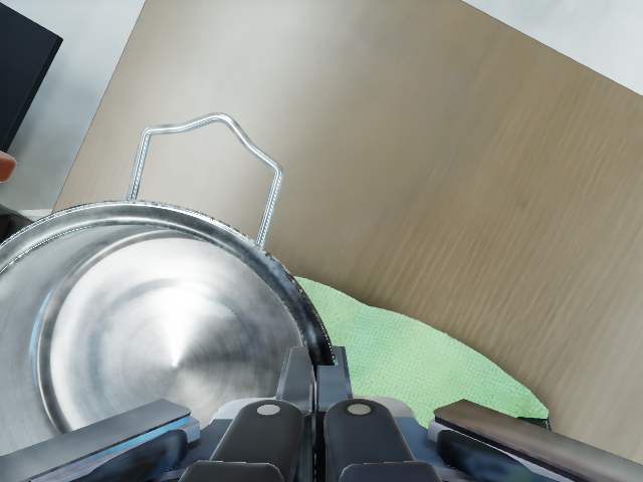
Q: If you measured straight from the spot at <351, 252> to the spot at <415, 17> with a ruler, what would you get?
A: I get 4.4 inches.
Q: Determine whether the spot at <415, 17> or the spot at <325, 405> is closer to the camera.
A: Looks like the spot at <325, 405>.
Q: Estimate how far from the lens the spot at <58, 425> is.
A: Around 5.5 inches.
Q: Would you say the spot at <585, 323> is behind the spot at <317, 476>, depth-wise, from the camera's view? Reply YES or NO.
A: YES.
